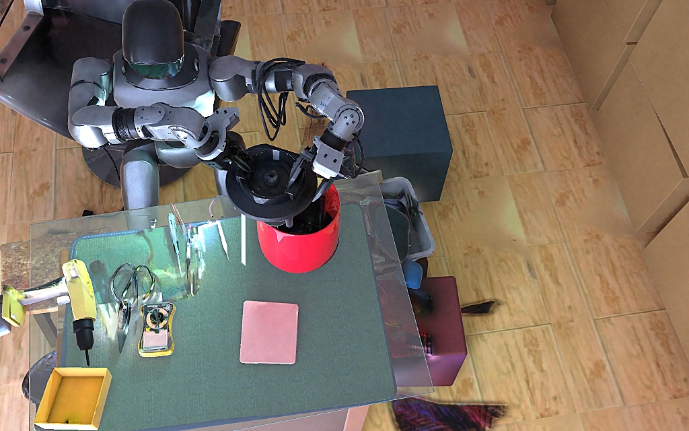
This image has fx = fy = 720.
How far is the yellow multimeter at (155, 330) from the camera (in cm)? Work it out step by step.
Physical span ≈ 12.3 cm
Edges: (155, 356), (157, 302)
Apparent span = √((157 − 155)² + (356 − 302)²) = 54 px
Distance = focal length × physical span ÷ apparent span = 720 × 12.3 ÷ 54 = 164.0 cm
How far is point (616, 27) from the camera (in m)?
2.60
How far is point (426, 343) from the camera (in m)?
2.14
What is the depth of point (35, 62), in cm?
221.7
